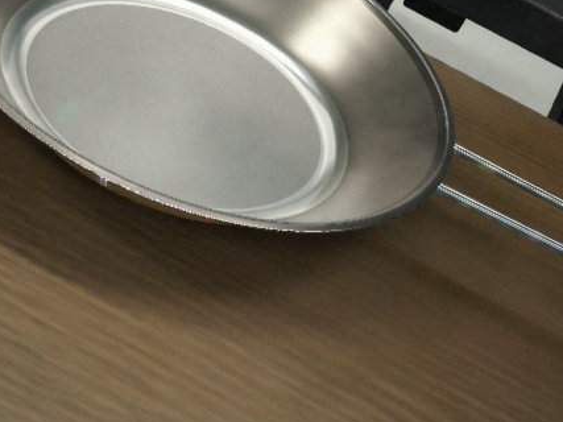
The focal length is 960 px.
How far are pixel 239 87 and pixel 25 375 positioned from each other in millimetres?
118

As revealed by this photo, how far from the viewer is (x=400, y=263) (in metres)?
0.24

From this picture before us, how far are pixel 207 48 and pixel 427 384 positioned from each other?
0.385 feet

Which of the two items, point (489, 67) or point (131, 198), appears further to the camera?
point (489, 67)

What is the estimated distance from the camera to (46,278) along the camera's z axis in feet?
0.63

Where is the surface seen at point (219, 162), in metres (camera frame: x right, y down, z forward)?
(-0.016, -0.012, 0.240)

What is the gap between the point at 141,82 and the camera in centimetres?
25.1

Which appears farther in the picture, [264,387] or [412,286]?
[412,286]

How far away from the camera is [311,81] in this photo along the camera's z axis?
0.924 ft

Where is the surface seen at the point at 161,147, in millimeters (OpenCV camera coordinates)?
(-30, -16, 235)

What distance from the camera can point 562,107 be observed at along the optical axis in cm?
40.9

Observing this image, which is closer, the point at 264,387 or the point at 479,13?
the point at 264,387

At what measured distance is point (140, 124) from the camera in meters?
0.24

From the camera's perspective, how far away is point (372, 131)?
263 millimetres

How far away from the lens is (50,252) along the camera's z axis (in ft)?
0.65

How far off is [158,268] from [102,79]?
6.3 cm

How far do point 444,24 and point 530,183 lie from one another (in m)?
0.23
